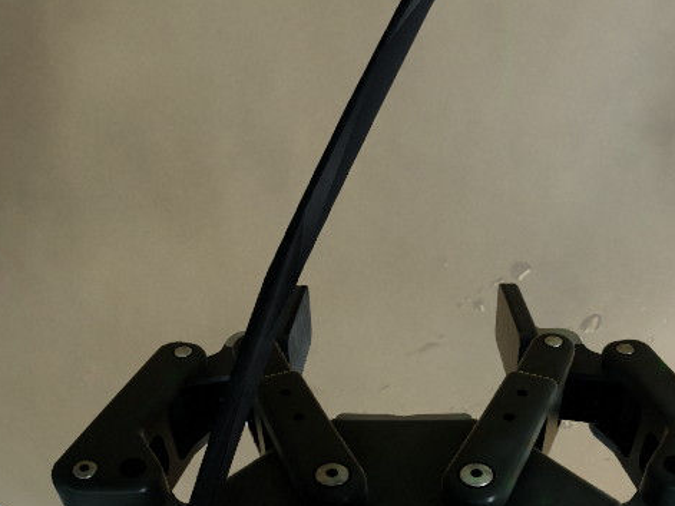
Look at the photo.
Operator: Estimate the distance from the camera to point 479,144. I need it in centimeters. Roughly is fine. Reply in plain English.
Robot: I'd estimate 34 centimetres.
Operator: Estimate the distance from the camera to point 380,373. I need it in centimeters. Roughly is fine. Reply in plain English.
Robot: I'd estimate 42 centimetres.
Operator: Estimate the distance from the camera to point 485,17. I need it in centimeters. Roughly is fine. Reply in plain English.
Robot: I'd estimate 31 centimetres.
Operator: Estimate the distance from the camera to point 410,66. I need it in centimeters. Roughly is fine. Reply in plain English.
Robot: I'd estimate 33 centimetres.
Operator: Estimate the distance from the camera to point 409,45. I need it in centimeters. Roughly is fine. Reply in plain English.
Robot: I'd estimate 8 centimetres.
Operator: Estimate the distance from the camera to point 457,168. I need it in centimeters. Roughly is fine. Reply in plain English.
Robot: I'd estimate 35 centimetres.
Operator: Tell me the distance between point 485,17 and point 479,144. I need it in centimeters. Roughly is fine. Reply in plain English.
Robot: My estimate is 8 centimetres.
